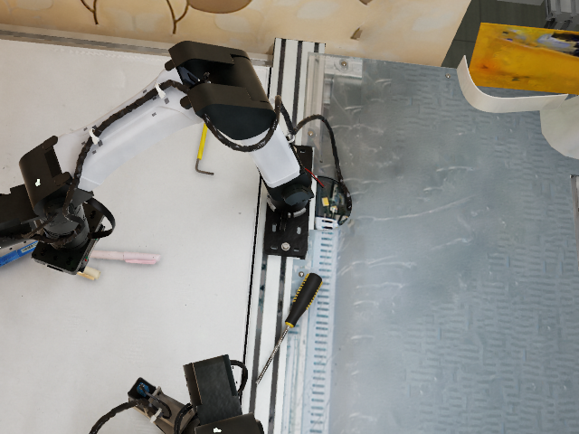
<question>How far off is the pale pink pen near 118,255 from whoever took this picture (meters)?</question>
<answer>1.27 m</answer>
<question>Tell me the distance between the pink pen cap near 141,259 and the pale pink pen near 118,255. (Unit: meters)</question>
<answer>0.04 m</answer>
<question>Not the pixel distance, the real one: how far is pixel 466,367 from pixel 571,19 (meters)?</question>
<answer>0.75 m</answer>
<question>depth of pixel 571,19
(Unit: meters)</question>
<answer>1.60 m</answer>
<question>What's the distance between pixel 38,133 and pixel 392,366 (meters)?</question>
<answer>0.68 m</answer>
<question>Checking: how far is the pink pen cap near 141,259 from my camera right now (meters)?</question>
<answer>1.27 m</answer>
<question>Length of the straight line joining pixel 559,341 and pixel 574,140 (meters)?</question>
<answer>0.37 m</answer>
